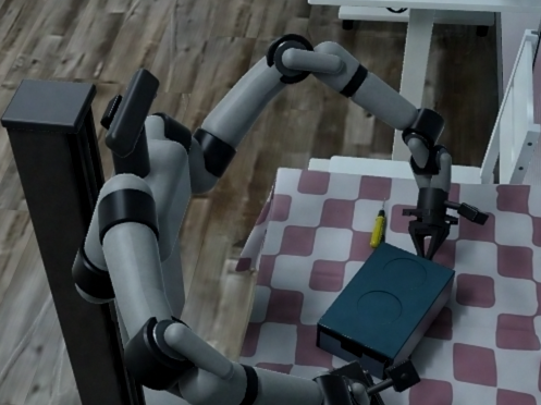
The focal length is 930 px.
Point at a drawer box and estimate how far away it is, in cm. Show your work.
Position in the image: (403, 290)
Opposite edges: (348, 282), (423, 334)
Span in pixels = sqrt((423 - 348)^2 + (334 - 282)^2) = 91 px
Physical span ≈ 16.2 cm
Depth = focal length * physical span / span in pixels = 930 * 16.2 / 91 = 165.6 cm
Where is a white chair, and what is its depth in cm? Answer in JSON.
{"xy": [511, 144], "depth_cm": 206.2}
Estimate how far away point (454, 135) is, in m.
3.185
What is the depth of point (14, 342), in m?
2.760
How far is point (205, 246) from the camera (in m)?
2.948
